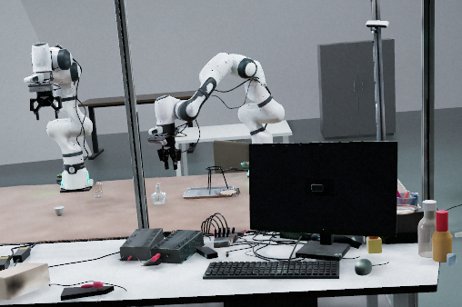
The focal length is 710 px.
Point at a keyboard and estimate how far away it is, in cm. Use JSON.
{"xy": [309, 272], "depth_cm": 236.1}
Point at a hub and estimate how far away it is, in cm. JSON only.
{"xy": [221, 239], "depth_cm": 279.5}
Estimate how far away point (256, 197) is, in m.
2.630
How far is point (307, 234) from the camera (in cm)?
274.1
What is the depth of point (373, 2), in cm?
376.0
